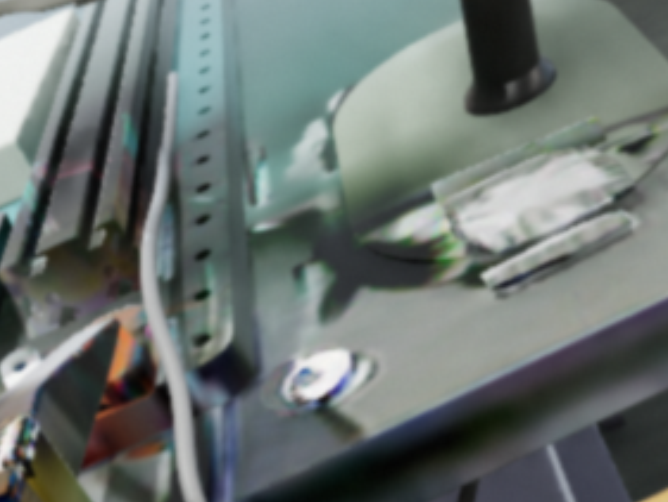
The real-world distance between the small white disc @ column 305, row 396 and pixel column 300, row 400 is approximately 0.2 cm.
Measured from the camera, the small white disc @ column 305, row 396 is 31.0 cm away.
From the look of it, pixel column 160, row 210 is 39.4 cm from the camera.
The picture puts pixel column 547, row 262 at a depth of 30.9 cm.
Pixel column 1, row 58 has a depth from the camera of 60.9 cm.
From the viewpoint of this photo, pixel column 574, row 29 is 42.6 cm away.
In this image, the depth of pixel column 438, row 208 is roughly 36.0 cm.
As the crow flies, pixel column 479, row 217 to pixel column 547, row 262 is 2.6 cm.
